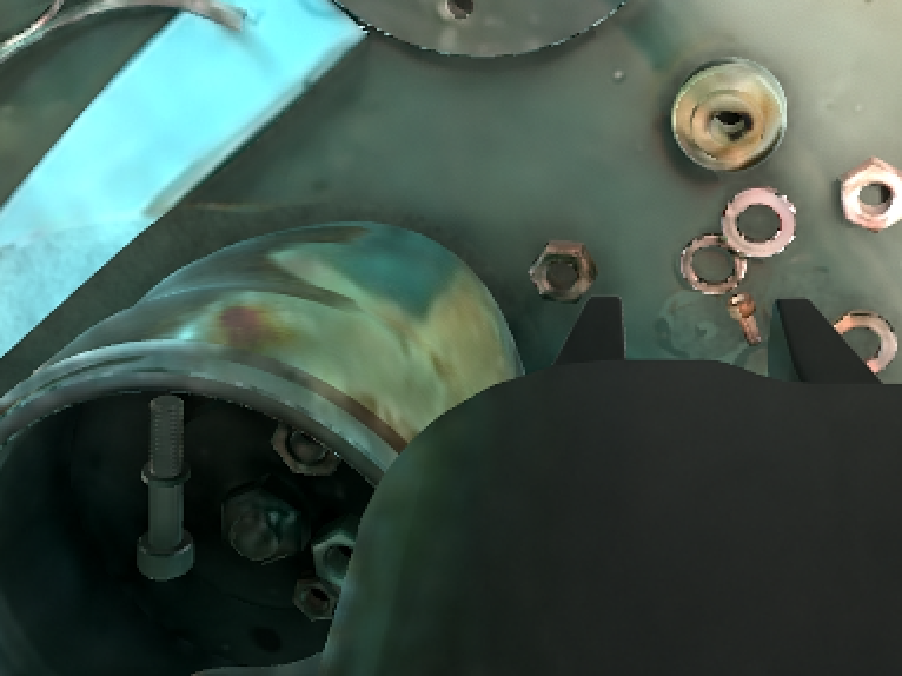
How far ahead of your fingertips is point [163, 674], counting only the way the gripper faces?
25 millimetres
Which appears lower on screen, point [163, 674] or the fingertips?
point [163, 674]
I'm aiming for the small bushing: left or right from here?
right
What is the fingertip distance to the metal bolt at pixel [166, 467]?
118 millimetres
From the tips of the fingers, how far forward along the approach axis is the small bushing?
73 millimetres
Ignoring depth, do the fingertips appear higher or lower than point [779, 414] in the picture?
higher
